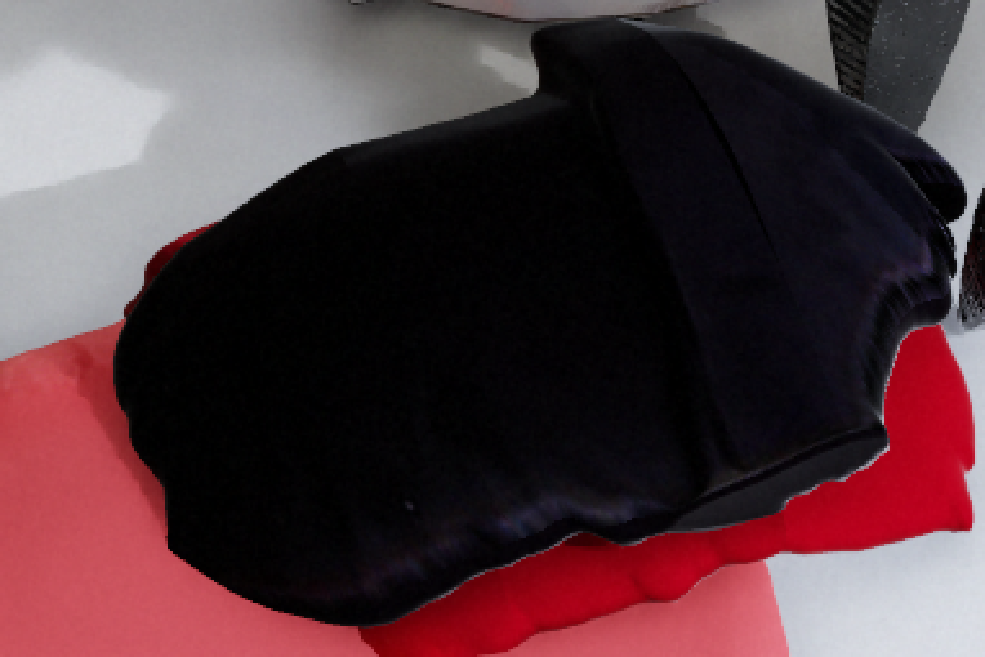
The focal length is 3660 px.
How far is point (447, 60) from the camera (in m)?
0.961
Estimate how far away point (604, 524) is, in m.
0.801
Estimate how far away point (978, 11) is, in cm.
97.0
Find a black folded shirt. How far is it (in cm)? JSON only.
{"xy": [625, 343], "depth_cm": 81.5}
